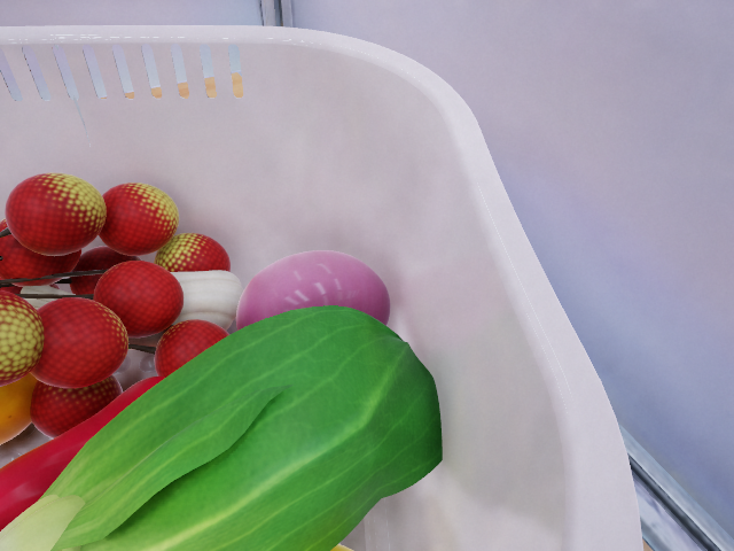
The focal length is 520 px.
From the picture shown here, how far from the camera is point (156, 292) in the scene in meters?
0.242

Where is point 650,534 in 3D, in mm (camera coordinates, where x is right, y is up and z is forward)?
(147, -134, 272)

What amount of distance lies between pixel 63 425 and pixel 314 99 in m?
0.186

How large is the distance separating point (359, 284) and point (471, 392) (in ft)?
0.313

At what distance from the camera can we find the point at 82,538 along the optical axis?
6.14 inches

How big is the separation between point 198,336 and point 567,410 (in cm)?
18.5

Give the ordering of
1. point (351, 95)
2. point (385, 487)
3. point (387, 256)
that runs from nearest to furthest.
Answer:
point (385, 487) → point (351, 95) → point (387, 256)

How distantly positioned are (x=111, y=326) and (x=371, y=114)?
0.145 m

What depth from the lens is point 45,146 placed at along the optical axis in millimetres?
262

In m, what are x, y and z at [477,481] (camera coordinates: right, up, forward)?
(0.032, -0.059, 0.151)

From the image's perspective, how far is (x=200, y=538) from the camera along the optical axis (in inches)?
5.90

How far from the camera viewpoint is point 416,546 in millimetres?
209

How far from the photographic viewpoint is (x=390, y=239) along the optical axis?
26.1 cm

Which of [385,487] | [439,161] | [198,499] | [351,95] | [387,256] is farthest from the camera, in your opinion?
[387,256]

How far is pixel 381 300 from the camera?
25.0 centimetres

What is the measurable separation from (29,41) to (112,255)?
0.104 meters

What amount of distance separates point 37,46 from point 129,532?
0.209 m

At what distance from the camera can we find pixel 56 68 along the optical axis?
240mm

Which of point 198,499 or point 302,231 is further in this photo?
point 302,231

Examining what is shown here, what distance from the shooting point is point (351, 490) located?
16.1 centimetres

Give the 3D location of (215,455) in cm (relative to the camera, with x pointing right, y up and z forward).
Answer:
(-4.5, -5.3, 15.5)

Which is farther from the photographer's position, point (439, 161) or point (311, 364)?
point (439, 161)

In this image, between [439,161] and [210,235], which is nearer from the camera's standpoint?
[439,161]
